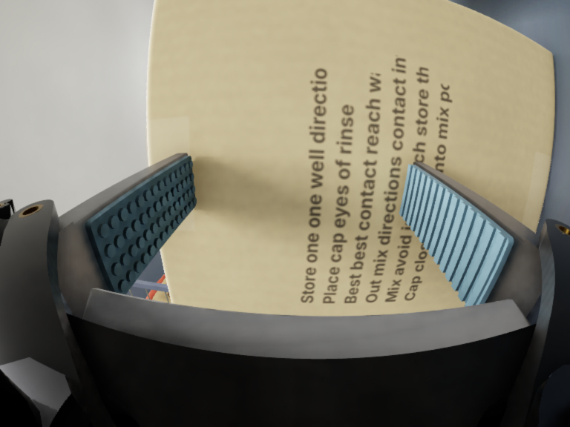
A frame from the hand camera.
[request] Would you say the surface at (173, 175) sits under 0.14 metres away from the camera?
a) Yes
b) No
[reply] a) Yes
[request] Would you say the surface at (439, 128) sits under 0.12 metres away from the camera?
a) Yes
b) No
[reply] a) Yes
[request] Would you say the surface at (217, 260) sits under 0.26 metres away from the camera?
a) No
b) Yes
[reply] b) Yes
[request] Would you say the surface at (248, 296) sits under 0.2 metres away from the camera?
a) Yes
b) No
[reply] a) Yes
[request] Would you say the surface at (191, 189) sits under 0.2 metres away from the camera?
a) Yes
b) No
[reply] a) Yes
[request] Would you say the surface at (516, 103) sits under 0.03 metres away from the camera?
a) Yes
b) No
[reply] b) No
